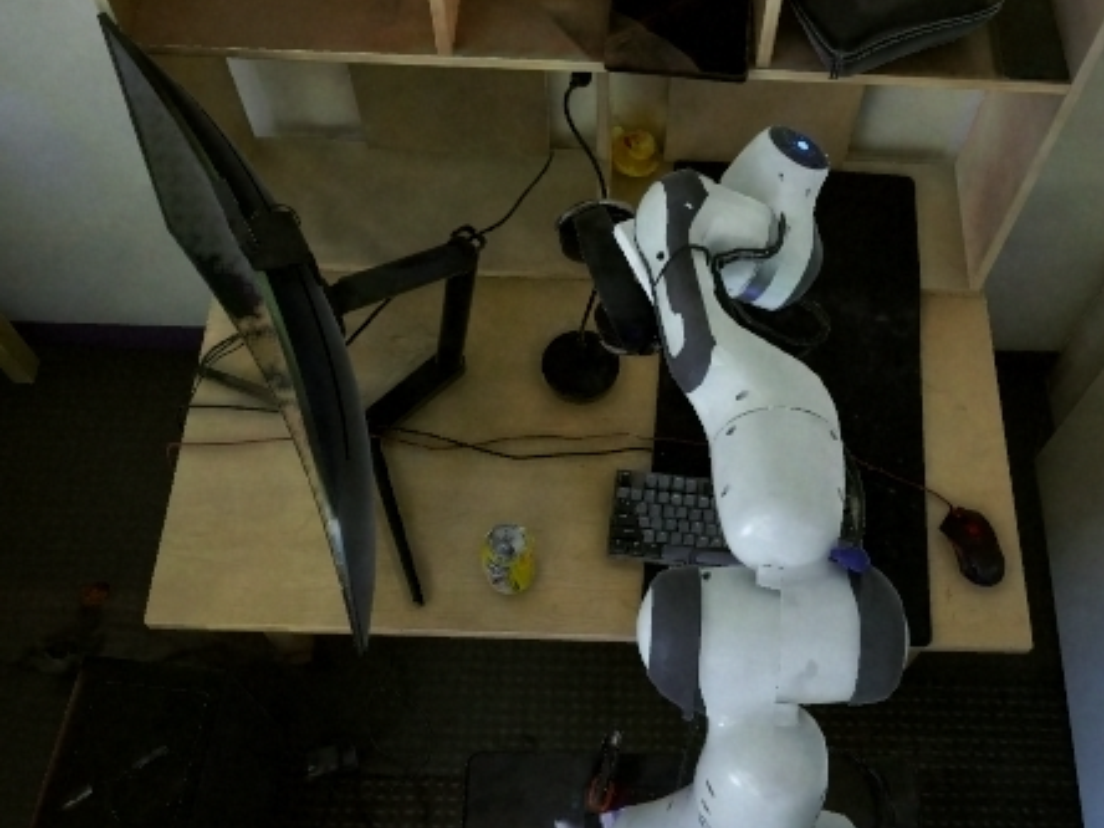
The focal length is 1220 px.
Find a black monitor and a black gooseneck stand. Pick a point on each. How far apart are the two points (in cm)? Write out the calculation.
Black monitor: at (279, 334), depth ≈ 126.6 cm
Black gooseneck stand: at (573, 356), depth ≈ 186.3 cm
Gap across the image ≈ 27.3 cm
Depth gap = 186.3 - 126.6 = 59.7 cm
Total distance = √(gap across the image² + depth gap²) = √(27.3² + 59.7²) = 65.6 cm
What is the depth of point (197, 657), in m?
2.411
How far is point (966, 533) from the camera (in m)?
1.734
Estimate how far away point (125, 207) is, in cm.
227.4
